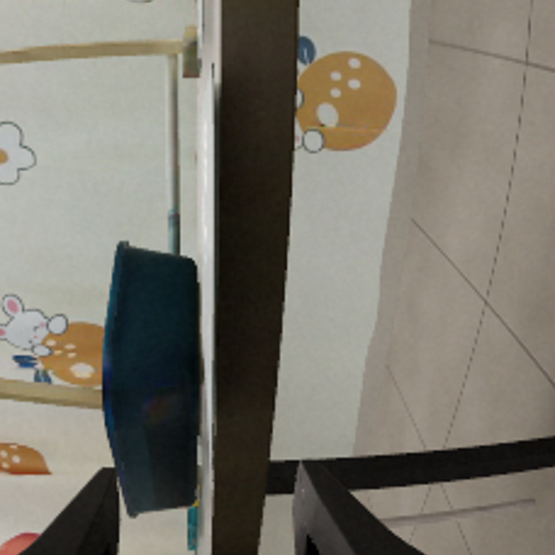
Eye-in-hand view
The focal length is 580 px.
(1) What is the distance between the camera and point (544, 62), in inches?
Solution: Point (544, 62) sits about 44.0 in away.
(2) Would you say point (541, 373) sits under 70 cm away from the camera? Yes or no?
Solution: No
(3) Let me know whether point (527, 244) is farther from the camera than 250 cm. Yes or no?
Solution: No
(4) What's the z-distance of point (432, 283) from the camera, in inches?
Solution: Close to 71.2 in.
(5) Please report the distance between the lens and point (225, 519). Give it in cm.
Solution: Close to 19.2 cm.
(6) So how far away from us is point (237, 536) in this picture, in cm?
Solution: About 19.7 cm.
